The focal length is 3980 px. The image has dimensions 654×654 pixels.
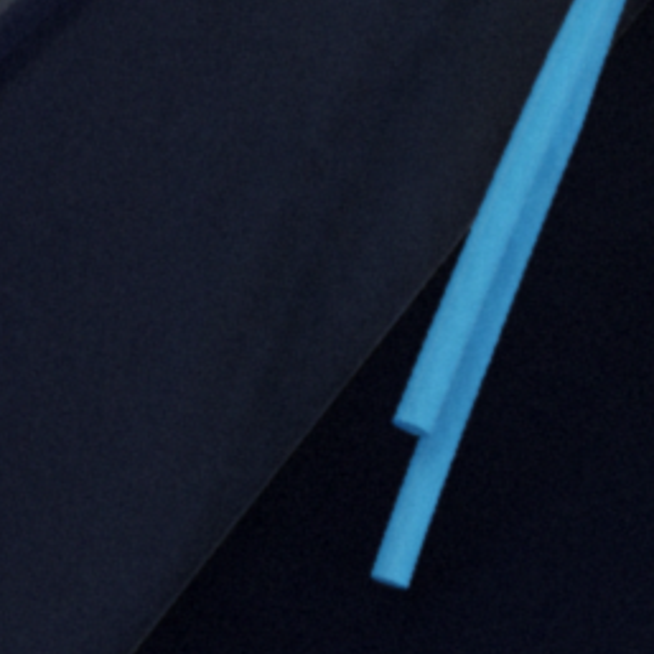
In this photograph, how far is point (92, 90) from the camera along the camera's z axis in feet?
1.490

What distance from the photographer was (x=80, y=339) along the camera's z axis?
473mm

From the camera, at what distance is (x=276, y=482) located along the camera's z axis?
55.7cm

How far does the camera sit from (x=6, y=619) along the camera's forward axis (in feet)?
1.565

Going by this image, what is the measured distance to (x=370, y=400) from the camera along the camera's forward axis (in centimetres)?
57.4

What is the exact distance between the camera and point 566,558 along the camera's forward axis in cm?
54.7

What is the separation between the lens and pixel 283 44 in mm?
510

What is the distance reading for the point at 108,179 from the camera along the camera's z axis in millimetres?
466

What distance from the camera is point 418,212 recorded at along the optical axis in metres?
0.585
